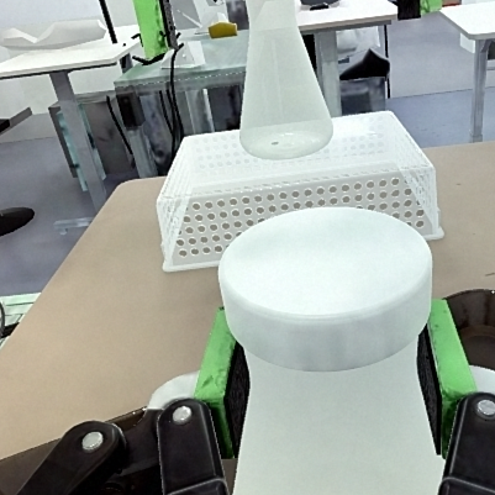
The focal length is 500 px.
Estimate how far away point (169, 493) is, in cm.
9.4
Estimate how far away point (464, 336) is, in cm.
37.6
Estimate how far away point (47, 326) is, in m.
0.46
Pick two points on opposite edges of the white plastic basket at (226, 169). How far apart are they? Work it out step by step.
Real size ≈ 26.7 cm
Edges: (157, 206), (435, 171)
Apparent size = √((435 − 157)² + (206 − 171)²) = 280 px
